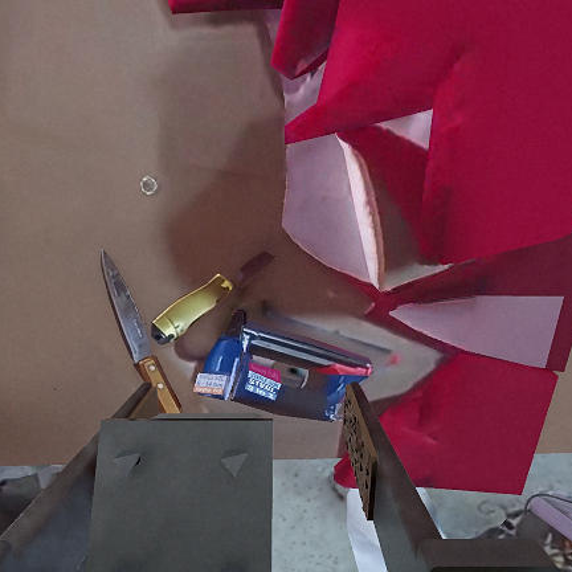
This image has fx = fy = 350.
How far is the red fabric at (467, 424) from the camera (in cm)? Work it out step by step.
True span ≈ 23.7 cm
Endpoints: (385, 412), (540, 436)
Span in the image = √((540 - 385)² + (436 - 412)²) = 157 px
Depth = focal length × true span / span in the image = 350 × 23.7 / 157 = 52.8 cm
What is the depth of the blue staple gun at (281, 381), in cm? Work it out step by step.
True span ≈ 12.7 cm
Endpoints: (269, 413), (300, 335)
Span in the image = √((300 - 269)² + (413 - 335)²) = 84 px
Depth = focal length × true span / span in the image = 350 × 12.7 / 84 = 52.9 cm
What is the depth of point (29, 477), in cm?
152.8
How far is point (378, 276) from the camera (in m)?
0.471
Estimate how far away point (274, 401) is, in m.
0.504
